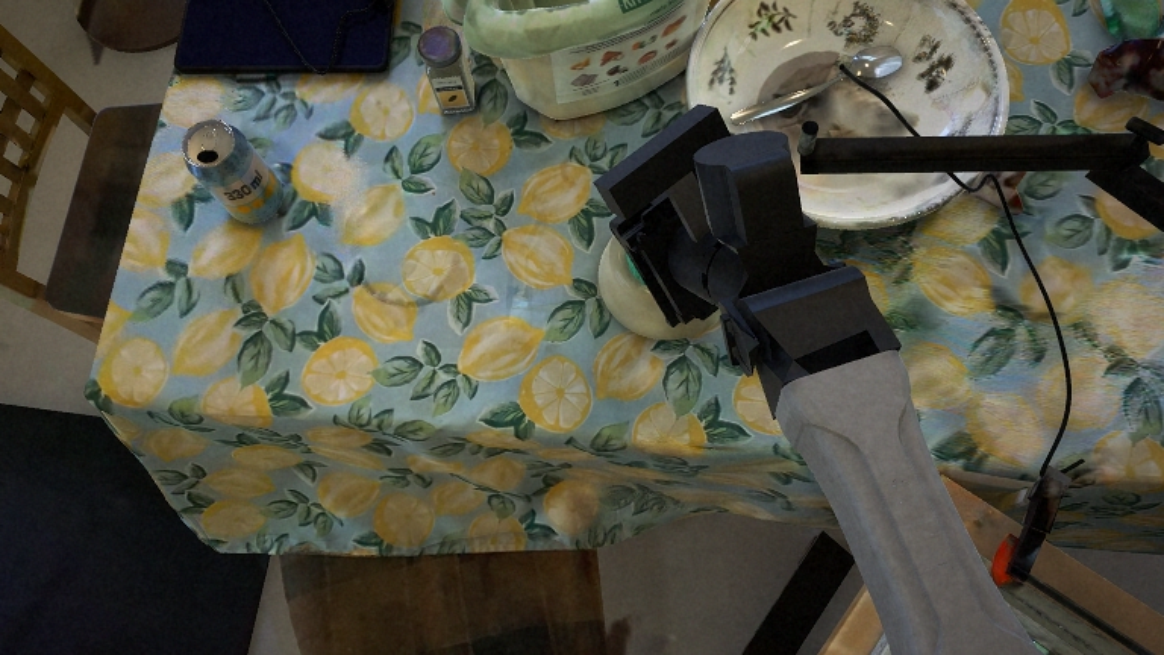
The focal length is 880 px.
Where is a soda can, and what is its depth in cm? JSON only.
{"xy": [214, 144], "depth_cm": 88.4}
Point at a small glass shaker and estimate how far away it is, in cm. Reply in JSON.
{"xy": [455, 90], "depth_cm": 97.2}
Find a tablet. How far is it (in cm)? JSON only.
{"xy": [232, 43], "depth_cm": 105.7}
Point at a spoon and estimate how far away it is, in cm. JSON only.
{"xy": [878, 58], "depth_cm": 97.2}
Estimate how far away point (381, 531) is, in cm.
113.8
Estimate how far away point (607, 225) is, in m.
0.96
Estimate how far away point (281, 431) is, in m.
0.96
